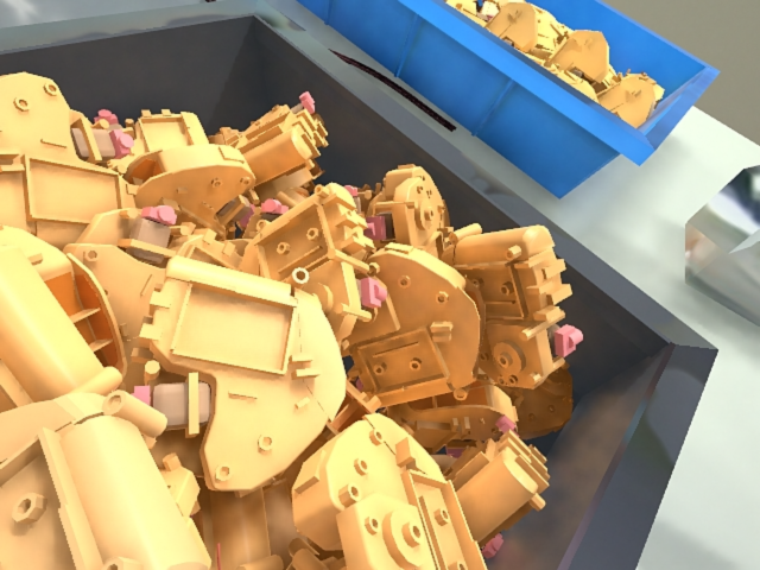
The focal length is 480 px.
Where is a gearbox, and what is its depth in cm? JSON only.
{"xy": [248, 410], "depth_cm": 16.8}
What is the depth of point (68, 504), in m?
0.10
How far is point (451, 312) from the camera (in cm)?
22.2
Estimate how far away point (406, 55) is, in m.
0.59
